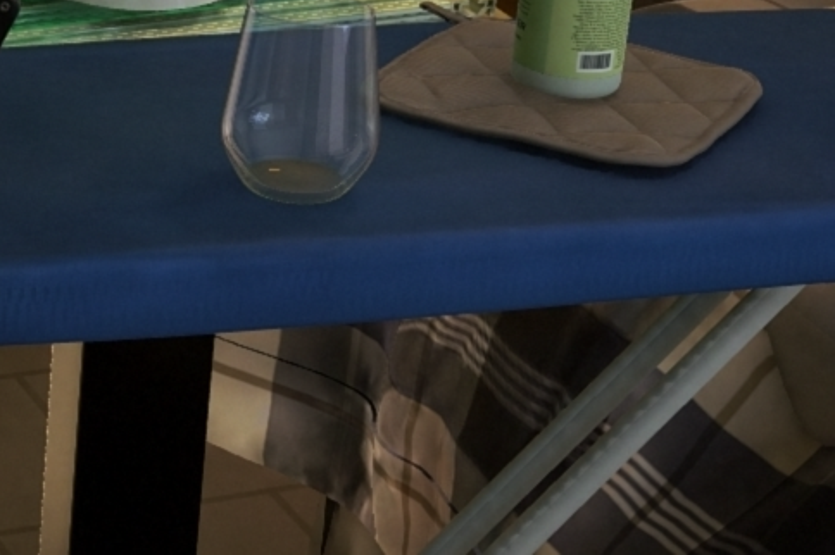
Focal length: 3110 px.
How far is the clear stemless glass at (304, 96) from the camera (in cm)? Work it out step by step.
True size ≈ 8.4 cm
Edges: (224, 96), (379, 96)
Size in the image = 379 - 224 = 155 px
Depth = focal length * true size / size in the image = 3110 * 8.4 / 155 = 168.5 cm
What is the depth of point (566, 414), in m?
1.994
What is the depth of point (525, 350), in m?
2.311
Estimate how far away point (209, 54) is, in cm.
193.3
